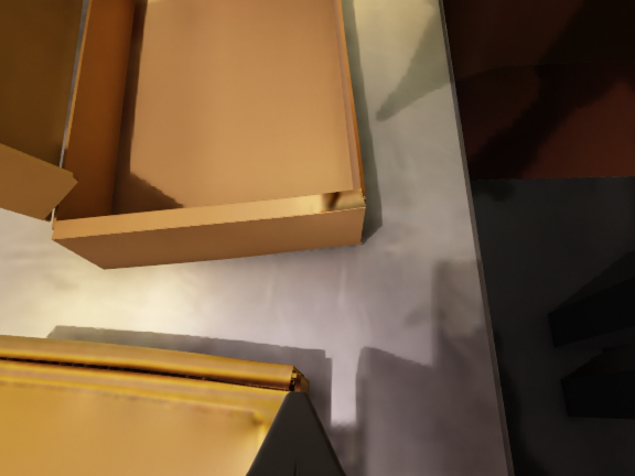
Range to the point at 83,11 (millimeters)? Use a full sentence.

By my estimate, the point at 83,11 is 267 mm from the camera.

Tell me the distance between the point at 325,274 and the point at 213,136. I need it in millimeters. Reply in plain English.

Straight-line distance, the point at 325,274 to the point at 213,136: 95 mm.

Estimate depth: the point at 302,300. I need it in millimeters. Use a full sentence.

The point at 302,300 lies at roughly 198 mm from the camera.

